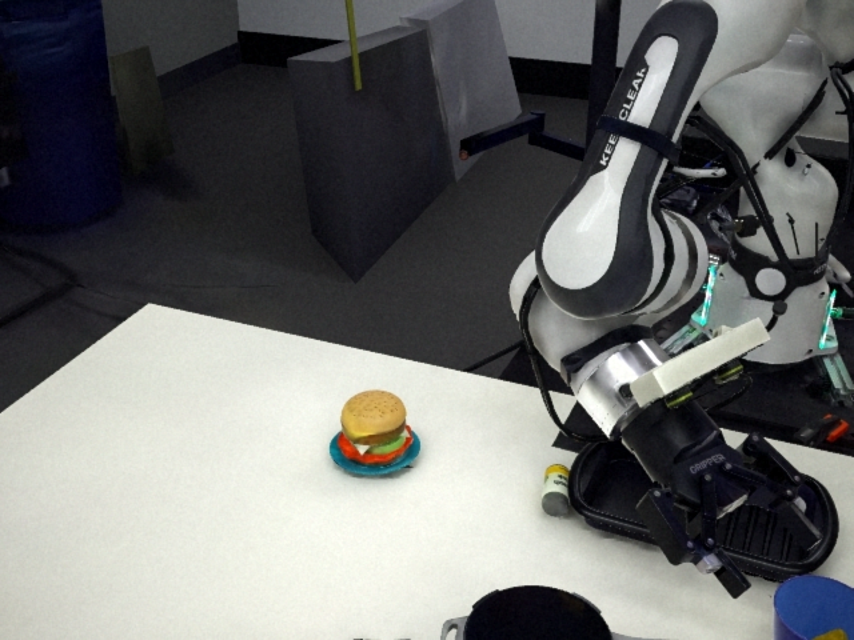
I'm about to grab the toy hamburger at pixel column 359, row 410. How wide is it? roughly 6.7cm
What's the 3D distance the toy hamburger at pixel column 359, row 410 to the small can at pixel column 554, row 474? About 21.1cm, straight-line.
